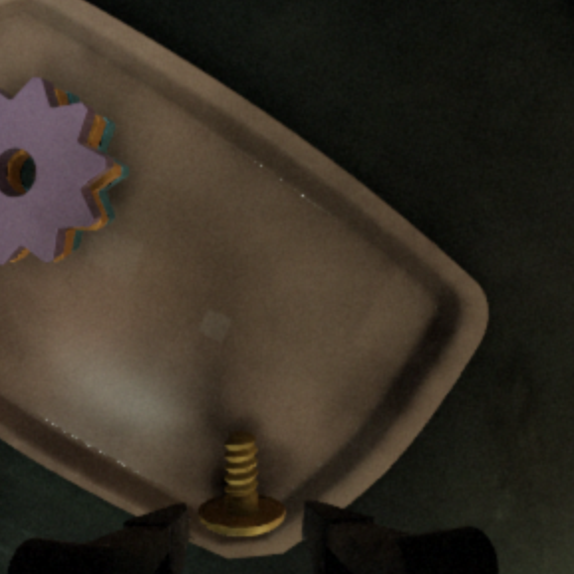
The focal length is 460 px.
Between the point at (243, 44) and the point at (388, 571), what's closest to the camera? the point at (388, 571)
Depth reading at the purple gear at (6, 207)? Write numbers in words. eleven centimetres
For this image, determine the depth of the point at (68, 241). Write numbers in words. twelve centimetres
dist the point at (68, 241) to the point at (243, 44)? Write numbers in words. eight centimetres
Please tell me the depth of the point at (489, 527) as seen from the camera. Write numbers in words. twenty centimetres
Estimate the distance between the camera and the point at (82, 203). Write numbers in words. eleven centimetres
